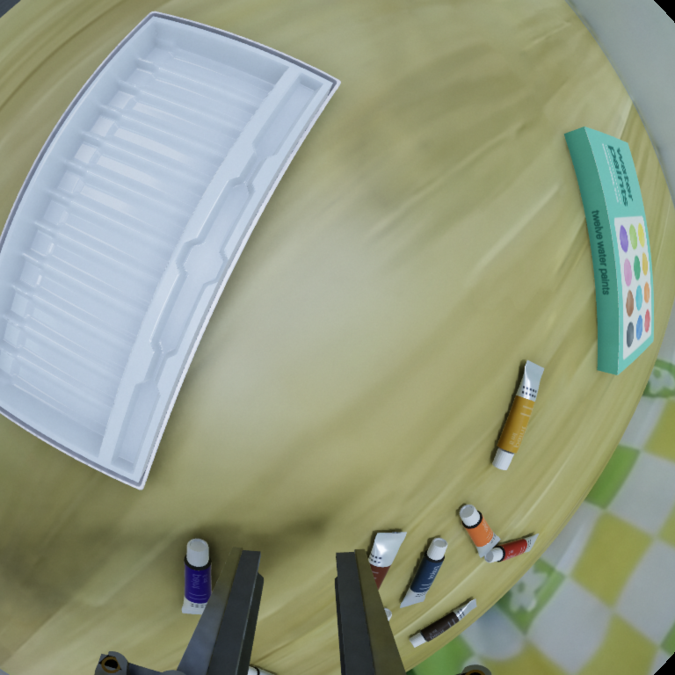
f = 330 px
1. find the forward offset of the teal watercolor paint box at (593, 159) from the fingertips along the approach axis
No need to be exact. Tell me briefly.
Looks like 5 cm.
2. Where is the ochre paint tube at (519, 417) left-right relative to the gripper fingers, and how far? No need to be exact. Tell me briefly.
12 cm right, approximately.
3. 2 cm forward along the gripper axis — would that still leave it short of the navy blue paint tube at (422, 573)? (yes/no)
yes
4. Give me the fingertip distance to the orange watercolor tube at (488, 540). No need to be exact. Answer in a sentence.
It measures 14 cm.
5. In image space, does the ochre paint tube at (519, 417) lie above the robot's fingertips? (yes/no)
Yes.
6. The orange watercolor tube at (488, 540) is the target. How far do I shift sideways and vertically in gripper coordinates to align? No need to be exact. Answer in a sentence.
The gripper should go 12 cm right and 4 cm down.
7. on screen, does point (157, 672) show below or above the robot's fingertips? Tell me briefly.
Point (157, 672) appears below the robot's fingertips in the photo.
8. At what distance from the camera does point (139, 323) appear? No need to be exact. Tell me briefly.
Somewhere near 11 cm.
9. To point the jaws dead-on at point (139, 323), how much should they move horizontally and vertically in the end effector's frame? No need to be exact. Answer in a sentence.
To line the gripper up with point (139, 323) in its own frame, it should move 6 cm left and 10 cm up.
